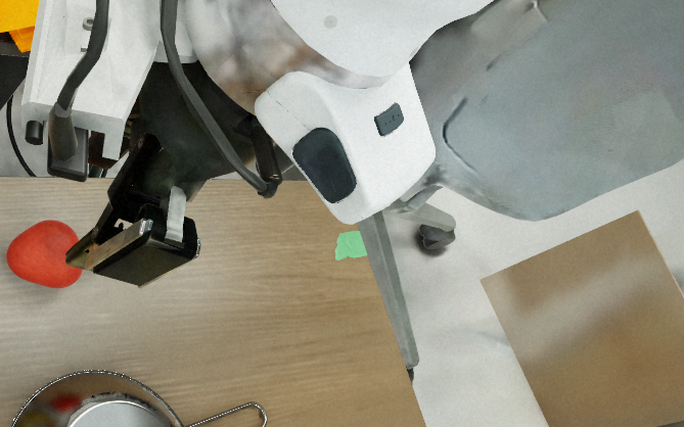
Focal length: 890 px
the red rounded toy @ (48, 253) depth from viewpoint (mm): 519
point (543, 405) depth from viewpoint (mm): 2074
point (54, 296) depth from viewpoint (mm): 551
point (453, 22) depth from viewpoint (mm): 1116
